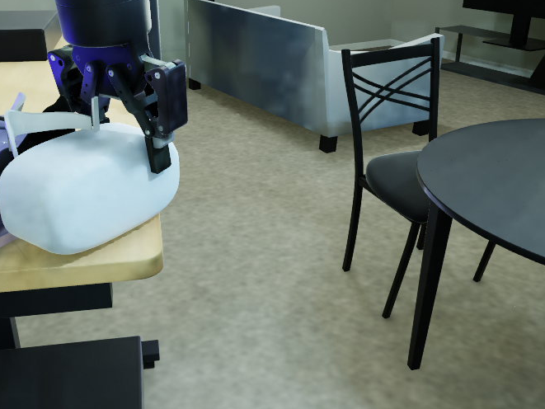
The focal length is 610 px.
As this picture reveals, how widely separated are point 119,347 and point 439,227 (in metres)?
0.97

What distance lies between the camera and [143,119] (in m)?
0.53

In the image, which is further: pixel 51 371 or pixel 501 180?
pixel 51 371

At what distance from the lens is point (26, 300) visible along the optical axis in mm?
542

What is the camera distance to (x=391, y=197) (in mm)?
2078

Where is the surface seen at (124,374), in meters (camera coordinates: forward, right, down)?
(1.631, -0.396, 0.457)

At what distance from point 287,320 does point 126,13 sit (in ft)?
6.07

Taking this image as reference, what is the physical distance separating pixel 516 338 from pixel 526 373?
18.4 cm

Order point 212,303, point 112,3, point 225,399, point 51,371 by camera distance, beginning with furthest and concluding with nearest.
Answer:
1. point 212,303
2. point 225,399
3. point 51,371
4. point 112,3

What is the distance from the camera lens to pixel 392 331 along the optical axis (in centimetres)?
218.2

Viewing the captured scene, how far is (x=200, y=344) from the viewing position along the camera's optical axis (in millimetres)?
2103

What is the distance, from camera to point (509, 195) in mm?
1409

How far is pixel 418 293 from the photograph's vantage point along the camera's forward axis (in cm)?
189.6

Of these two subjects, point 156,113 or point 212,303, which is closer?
point 156,113

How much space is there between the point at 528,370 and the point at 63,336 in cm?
157.0

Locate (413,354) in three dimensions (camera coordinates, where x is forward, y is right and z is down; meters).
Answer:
(1.970, 0.451, 0.480)

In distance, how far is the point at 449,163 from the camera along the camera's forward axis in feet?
5.21
